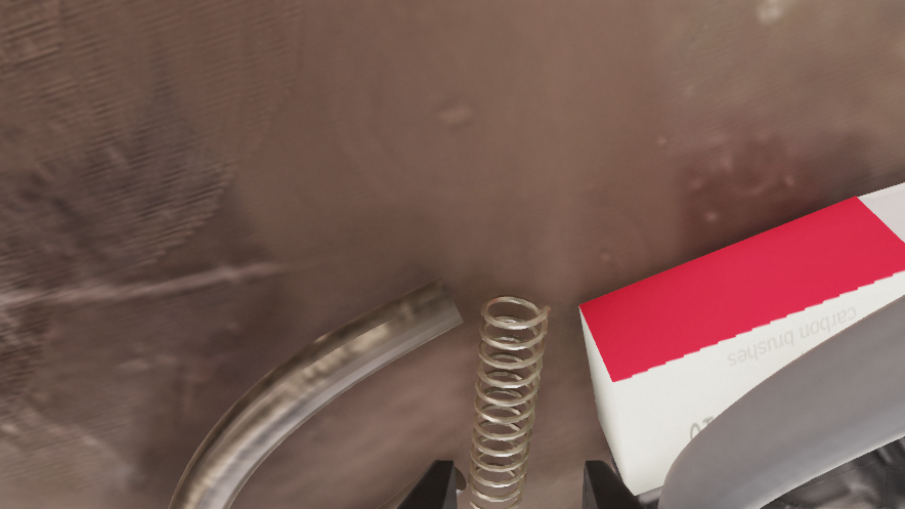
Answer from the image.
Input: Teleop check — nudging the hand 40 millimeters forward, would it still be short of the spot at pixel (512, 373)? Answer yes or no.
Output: no
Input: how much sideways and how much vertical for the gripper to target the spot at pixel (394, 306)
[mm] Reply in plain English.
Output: Slide 19 millimeters left and 27 millimeters up.
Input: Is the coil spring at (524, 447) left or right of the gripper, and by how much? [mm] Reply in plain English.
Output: Roughly 1 millimeter right for the coil spring at (524, 447).
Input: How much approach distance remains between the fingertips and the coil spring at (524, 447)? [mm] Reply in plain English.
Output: That'd be 15 millimeters.
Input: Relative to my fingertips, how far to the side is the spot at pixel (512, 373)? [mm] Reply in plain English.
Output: 1 millimeter left, approximately.
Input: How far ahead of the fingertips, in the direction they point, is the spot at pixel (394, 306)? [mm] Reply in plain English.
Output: The spot at pixel (394, 306): 10 millimeters.
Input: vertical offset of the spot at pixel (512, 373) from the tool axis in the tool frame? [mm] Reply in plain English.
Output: 7 millimeters up relative to the gripper axis.
